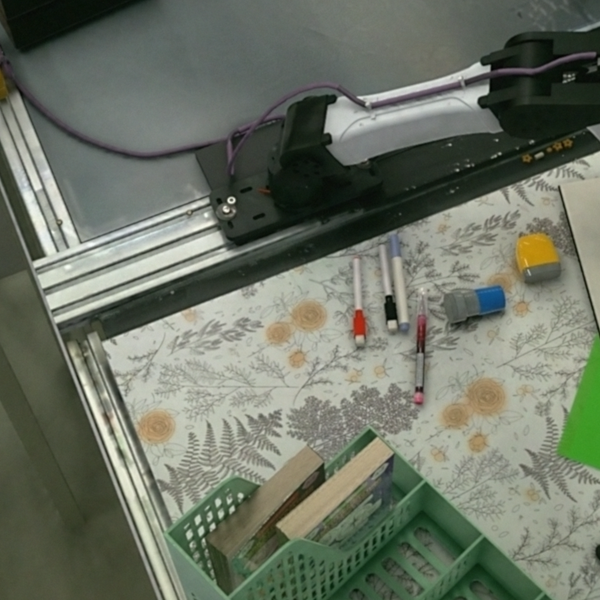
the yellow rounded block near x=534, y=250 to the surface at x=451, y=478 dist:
0.29m.
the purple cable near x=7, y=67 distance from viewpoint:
1.78m.
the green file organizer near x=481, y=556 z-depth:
1.49m.
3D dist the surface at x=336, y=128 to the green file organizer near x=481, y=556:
0.48m.
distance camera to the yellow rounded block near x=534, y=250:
1.67m.
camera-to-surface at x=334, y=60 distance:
1.82m.
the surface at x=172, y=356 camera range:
1.64m.
